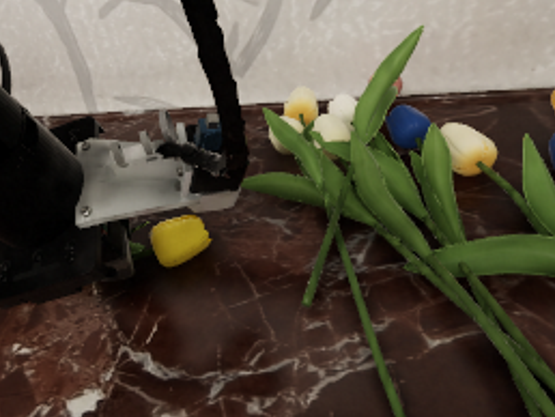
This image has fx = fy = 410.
What's the camera depth reading for the yellow tulip near (x=186, y=243)?
A: 17.3 inches
B: 11.7 inches
B
closer one? pixel (x=130, y=413) / pixel (x=29, y=327)
A: pixel (x=130, y=413)
B: pixel (x=29, y=327)
A
Estimate the true distance between pixel (x=416, y=220) and pixel (x=125, y=175).
A: 89.4 inches
B: 41.1 inches
C: 8.7 inches
D: 18.9 inches
C
Tell me the distance from the camera to pixel (x=416, y=220).
A: 26.2 inches
B: 18.4 inches
C: 12.9 inches
C
how much deeper in the frame is pixel (x=242, y=265) than pixel (x=1, y=173)
A: 24.4 inches
B: 48.9 inches
C: 12.2 inches
D: 6.1 inches
D
Report the depth value at pixel (x=289, y=321).
A: 17.3 inches
B: 10.6 inches
C: 28.3 inches
D: 46.3 inches
B
I want to know how far pixel (x=125, y=175) is from the camera.
A: 8.0 inches
B: 4.7 inches
A
